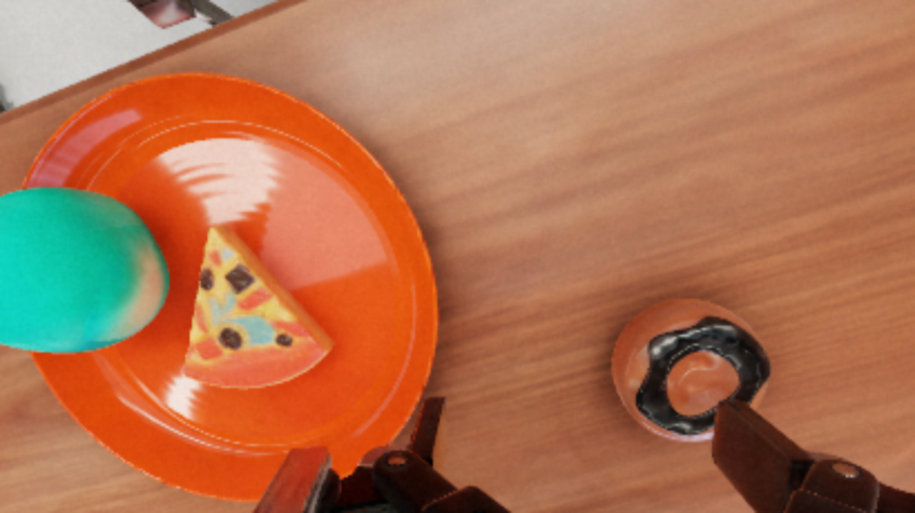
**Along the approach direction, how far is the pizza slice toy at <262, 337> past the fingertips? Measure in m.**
0.035 m

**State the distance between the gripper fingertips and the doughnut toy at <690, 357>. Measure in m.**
0.060 m

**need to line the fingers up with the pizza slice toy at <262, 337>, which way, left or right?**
left

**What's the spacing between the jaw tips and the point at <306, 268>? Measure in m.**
0.128 m

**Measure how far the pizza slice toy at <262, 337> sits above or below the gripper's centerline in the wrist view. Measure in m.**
up by 0.013 m

